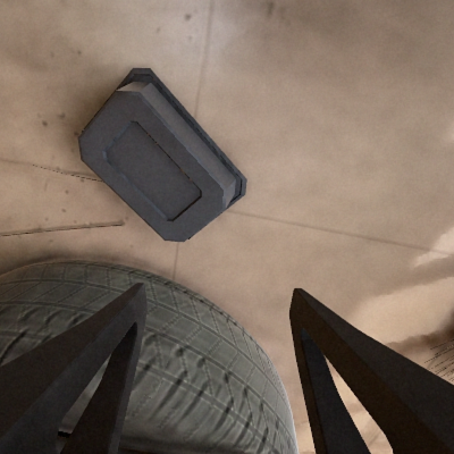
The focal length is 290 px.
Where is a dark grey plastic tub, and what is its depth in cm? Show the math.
Pixel: (177, 150)
Endpoints: (105, 102), (210, 222)
Size in pixels = sqrt((210 - 105)**2 + (222 - 102)**2) = 159 px
Physical size ~ 15.9 cm
Depth = focal length * physical size / size in pixels = 290 * 15.9 / 159 = 29.0 cm
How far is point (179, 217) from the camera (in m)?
0.318
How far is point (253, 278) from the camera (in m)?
0.409
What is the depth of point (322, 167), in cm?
32.9
